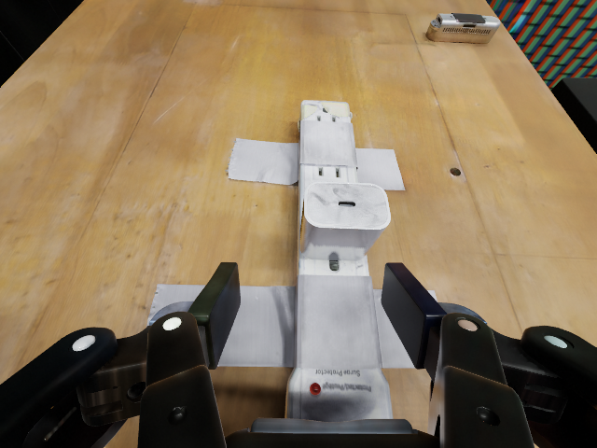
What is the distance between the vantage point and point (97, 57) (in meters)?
0.29

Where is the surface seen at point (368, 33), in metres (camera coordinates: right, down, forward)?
(0.095, -0.258, 0.344)

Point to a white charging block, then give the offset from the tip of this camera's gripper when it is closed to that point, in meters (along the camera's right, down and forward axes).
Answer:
(360,212), offset (0.024, -0.030, 0.000)

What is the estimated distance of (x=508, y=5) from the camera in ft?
2.12

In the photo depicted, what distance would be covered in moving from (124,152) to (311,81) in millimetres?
203

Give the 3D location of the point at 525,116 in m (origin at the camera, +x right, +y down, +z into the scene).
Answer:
(0.244, -0.116, 0.273)

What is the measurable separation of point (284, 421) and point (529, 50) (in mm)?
1092

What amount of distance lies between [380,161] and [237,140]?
0.13 metres

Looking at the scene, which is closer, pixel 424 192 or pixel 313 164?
pixel 313 164

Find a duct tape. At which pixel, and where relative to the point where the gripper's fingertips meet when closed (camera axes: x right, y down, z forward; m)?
(336,144), offset (0.023, -0.087, 0.079)

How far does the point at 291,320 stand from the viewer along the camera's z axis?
6.19 inches

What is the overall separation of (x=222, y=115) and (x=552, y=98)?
1.212 feet

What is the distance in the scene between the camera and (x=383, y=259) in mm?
187

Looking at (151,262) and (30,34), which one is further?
(30,34)

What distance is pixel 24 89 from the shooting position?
25.9 centimetres

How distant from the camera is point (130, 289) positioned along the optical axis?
0.17m

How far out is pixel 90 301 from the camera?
6.44 inches

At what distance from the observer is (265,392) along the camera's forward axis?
0.14 metres

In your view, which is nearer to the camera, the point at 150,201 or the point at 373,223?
the point at 373,223
